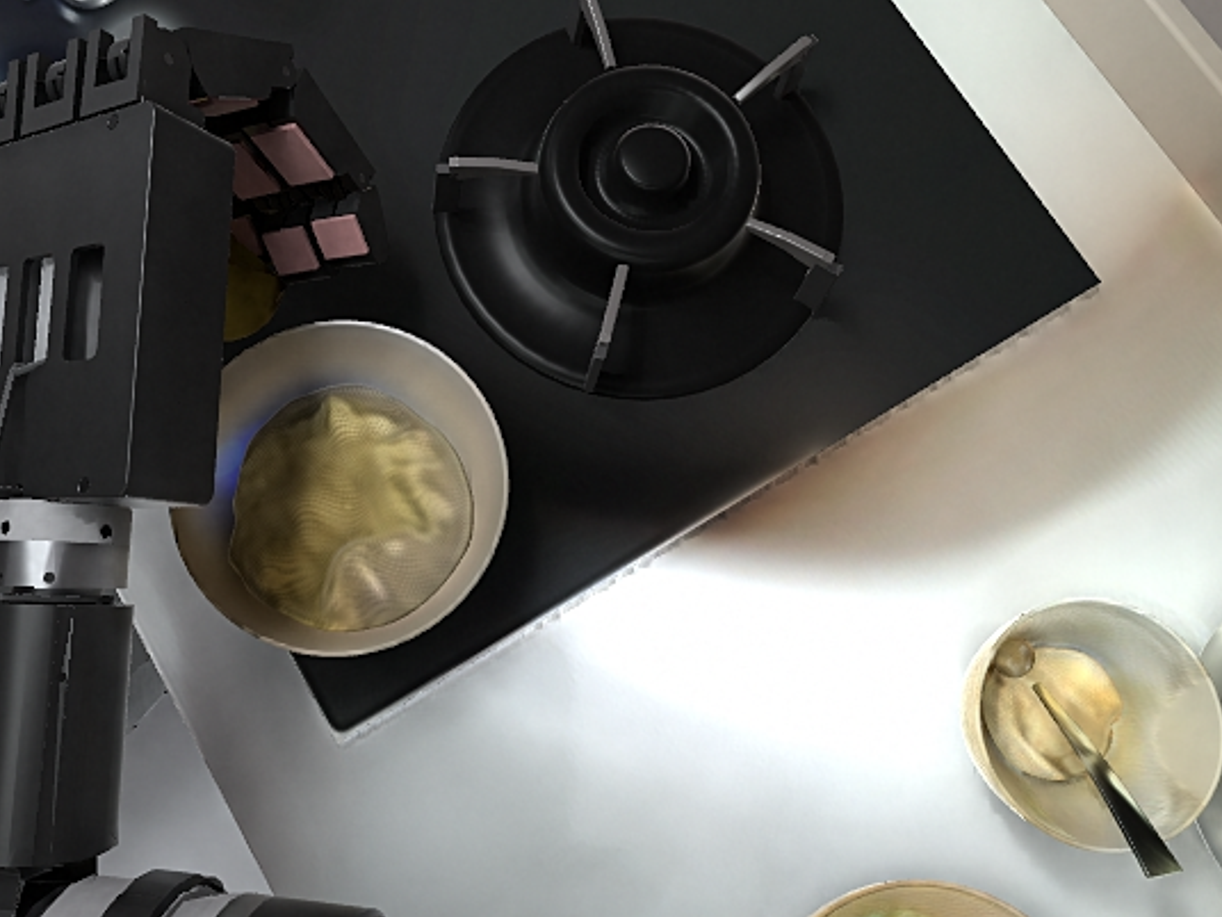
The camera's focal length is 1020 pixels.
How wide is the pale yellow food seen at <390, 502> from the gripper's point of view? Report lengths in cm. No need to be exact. about 11 centimetres
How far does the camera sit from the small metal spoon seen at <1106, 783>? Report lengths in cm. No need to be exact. about 43 centimetres
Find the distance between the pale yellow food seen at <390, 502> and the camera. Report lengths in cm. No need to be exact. about 46 centimetres
